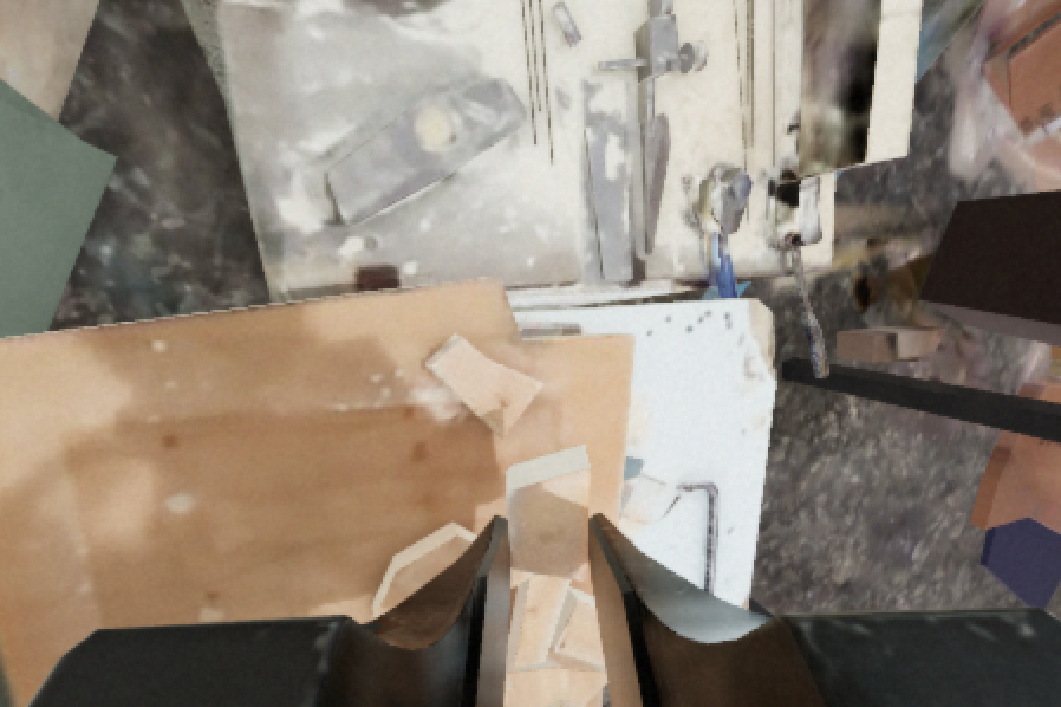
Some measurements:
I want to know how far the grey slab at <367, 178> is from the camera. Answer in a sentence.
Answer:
In camera coordinates, the grey slab at <367, 178> has a depth of 233 millimeters.
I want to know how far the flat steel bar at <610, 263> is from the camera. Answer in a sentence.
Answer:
In camera coordinates, the flat steel bar at <610, 263> has a depth of 305 millimeters.
